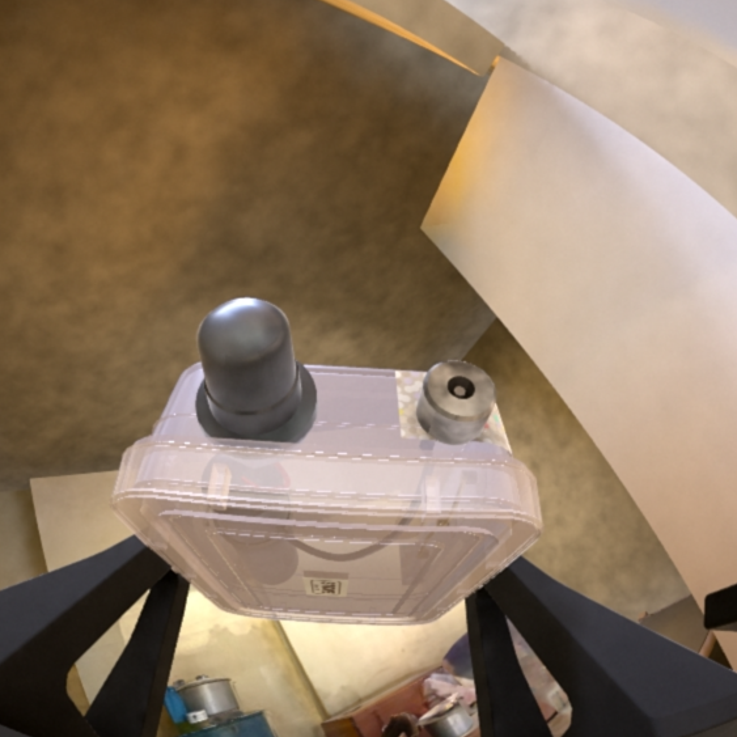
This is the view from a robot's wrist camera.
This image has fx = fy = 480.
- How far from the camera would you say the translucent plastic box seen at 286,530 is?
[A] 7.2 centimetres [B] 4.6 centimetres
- A
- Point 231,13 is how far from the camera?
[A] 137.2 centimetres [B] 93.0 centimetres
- A
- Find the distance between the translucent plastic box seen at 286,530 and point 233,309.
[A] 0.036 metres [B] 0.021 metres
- A
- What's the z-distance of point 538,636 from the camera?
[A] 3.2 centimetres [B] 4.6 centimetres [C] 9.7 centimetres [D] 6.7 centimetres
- D
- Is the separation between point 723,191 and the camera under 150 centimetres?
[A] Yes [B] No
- A
